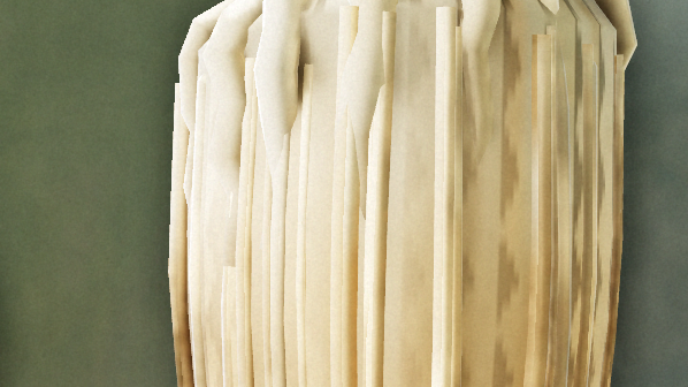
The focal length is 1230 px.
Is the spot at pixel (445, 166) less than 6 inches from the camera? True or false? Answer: True.
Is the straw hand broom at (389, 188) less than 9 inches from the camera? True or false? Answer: True.
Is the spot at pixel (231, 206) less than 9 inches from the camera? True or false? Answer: True.
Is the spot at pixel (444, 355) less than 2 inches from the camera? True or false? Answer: False.
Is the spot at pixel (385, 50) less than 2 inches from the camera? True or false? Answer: False.
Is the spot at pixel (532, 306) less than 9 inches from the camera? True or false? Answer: True.
